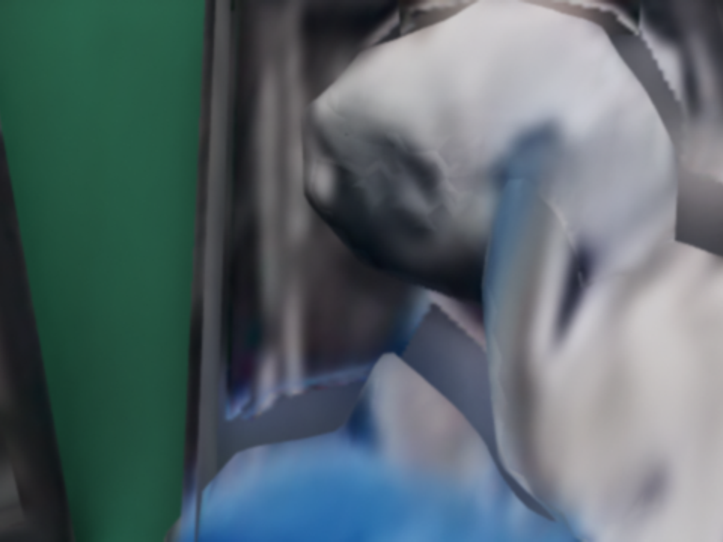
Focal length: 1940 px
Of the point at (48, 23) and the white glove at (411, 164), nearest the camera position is the white glove at (411, 164).
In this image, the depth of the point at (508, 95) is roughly 55.1 centimetres.
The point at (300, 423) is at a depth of 52.5 centimetres.
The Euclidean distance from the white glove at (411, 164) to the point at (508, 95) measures 4.0 centimetres.
